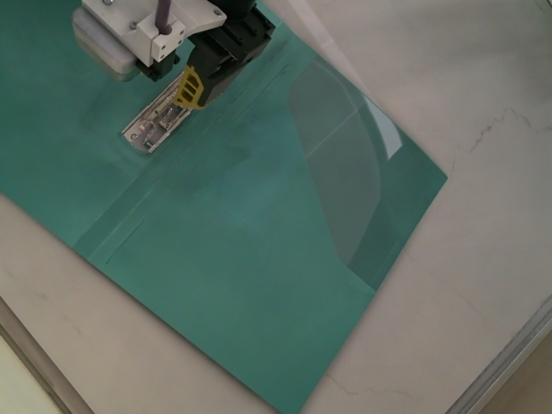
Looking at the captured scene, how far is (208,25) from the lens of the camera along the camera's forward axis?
0.267 meters

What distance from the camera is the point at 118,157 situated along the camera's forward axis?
393 mm

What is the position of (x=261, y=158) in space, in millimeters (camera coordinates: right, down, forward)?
(-14, -48, 425)

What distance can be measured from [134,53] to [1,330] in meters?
0.275

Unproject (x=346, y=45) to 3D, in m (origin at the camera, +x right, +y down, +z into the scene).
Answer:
(0.078, -0.180, 0.474)

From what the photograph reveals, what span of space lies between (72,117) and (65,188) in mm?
65

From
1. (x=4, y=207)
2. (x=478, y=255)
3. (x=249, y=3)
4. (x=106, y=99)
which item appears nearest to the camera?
(x=249, y=3)

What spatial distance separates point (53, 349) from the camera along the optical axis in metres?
0.364

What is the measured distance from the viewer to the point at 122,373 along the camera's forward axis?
14.78 inches

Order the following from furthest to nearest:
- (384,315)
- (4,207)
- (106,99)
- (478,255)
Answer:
(478,255), (384,315), (106,99), (4,207)

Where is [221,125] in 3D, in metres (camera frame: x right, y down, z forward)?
(-0.054, -0.080, 0.421)

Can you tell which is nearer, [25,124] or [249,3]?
[249,3]

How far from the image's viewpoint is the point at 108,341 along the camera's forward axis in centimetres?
37.6

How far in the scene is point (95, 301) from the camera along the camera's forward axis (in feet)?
1.237

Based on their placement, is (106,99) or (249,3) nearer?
(249,3)

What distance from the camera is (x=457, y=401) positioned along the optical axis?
0.462 m

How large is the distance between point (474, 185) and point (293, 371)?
0.970ft

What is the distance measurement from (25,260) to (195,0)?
260 millimetres

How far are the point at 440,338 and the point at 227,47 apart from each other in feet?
1.214

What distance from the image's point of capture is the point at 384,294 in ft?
1.475

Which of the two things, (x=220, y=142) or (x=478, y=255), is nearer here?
(x=220, y=142)

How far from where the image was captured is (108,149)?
0.392 meters

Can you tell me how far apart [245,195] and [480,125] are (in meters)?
0.301
